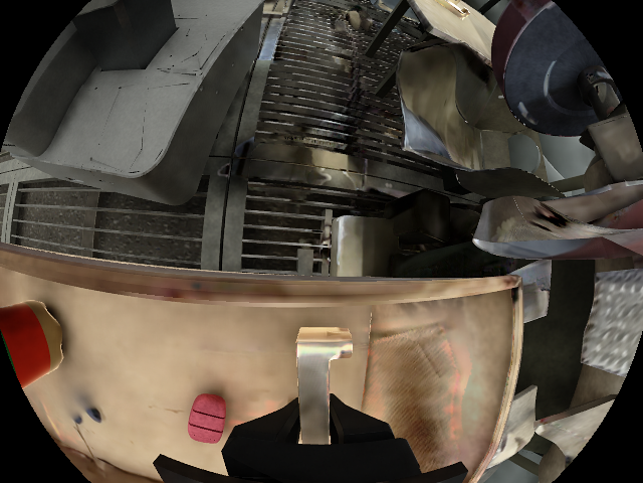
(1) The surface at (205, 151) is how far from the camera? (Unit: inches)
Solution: 15.5 in.
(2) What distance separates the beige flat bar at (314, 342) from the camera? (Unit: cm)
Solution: 11.6 cm.
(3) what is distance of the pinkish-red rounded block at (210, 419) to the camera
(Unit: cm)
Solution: 11.9 cm.
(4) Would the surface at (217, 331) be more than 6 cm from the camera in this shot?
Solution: Yes.
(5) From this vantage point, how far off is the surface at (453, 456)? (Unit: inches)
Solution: 3.2 in.
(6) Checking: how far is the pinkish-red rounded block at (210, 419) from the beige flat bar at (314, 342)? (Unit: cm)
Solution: 10.8 cm.
